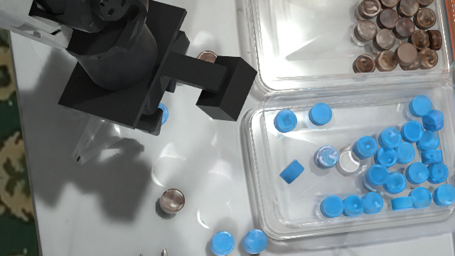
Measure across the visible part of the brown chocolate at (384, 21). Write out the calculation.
Physical size ≈ 2.0 cm
Opposite edges: (379, 27), (395, 11)
Apparent size = √((395 - 379)² + (27 - 11)²) = 23 px
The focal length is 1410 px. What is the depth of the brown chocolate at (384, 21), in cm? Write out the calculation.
Depth = focal length · physical size / apparent size = 1410 · 2.0 / 23 = 122.6 cm
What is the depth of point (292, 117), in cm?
119.3
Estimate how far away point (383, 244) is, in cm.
120.0
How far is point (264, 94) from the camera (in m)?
1.204
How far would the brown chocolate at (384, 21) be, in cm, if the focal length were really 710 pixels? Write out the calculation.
Depth = focal length · physical size / apparent size = 710 · 2.0 / 23 = 61.7 cm
